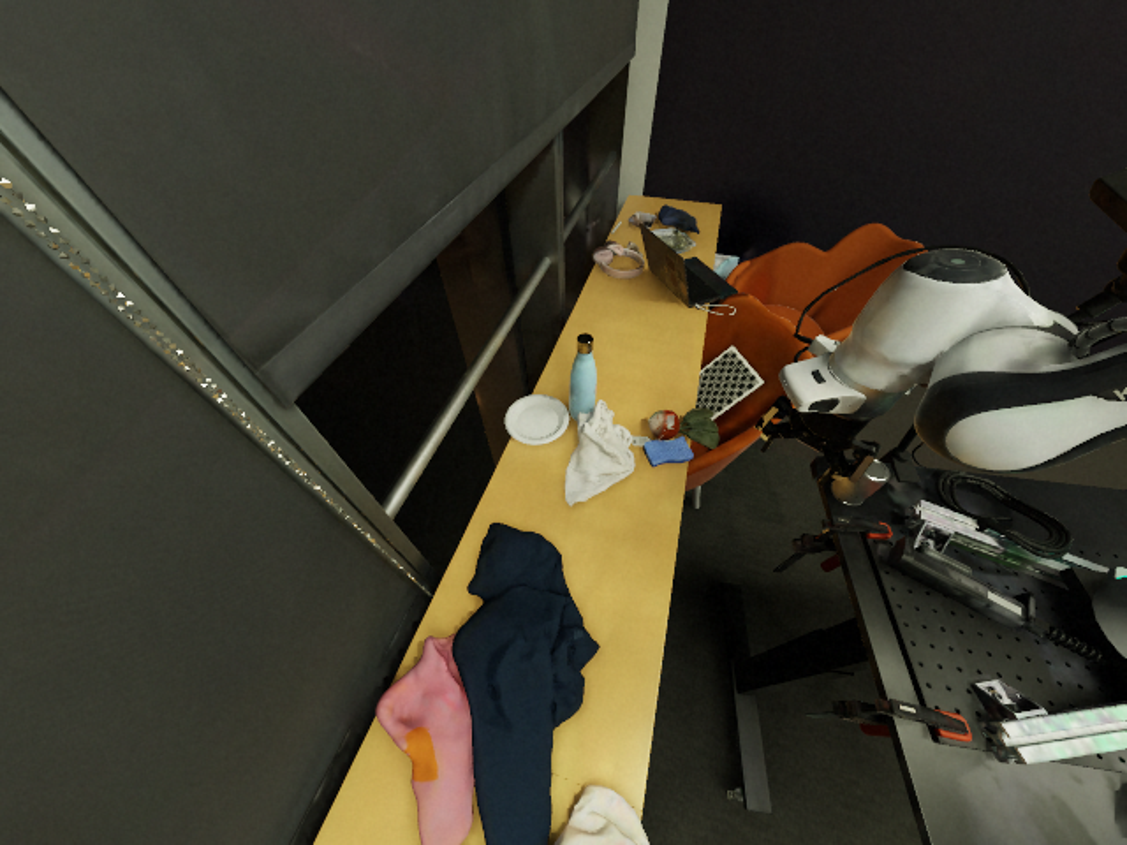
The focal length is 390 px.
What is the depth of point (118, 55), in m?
0.248
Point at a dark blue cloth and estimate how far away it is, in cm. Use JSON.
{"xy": [525, 698], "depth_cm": 64.3}
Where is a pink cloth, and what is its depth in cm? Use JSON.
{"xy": [409, 719], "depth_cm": 64.6}
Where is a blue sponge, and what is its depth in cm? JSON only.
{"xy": [668, 448], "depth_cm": 97.9}
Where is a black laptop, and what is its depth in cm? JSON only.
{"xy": [696, 275], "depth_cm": 147.7}
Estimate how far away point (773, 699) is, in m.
1.278
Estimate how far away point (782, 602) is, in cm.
146.0
